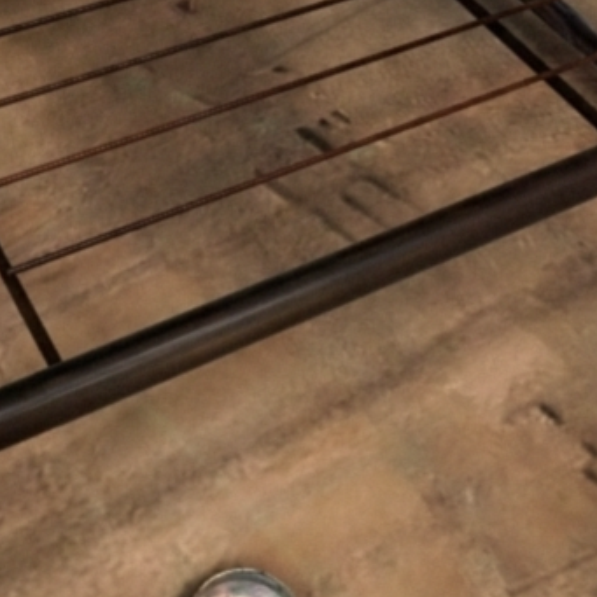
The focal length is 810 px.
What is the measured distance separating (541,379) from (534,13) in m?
0.251

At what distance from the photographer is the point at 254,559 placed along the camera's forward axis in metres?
0.311

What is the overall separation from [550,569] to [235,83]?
0.304 meters

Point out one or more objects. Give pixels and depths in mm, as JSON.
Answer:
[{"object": "dark wire rack", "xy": [231, 317], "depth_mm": 201}]

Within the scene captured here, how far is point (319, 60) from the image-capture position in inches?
19.79

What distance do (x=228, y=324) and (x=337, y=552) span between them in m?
0.157

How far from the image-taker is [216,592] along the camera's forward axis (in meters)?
0.296

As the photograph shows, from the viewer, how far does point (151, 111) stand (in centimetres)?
45.5

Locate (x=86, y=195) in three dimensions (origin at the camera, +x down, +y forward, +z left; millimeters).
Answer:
(-52, 410, 108)

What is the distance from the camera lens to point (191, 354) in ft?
0.641

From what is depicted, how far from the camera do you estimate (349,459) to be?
1.138ft

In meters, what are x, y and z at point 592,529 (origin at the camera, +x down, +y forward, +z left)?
(0.096, 0.349, -0.119)

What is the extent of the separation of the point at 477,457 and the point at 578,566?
57 mm

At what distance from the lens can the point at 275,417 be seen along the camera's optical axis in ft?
1.156

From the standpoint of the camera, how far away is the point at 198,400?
13.79 inches
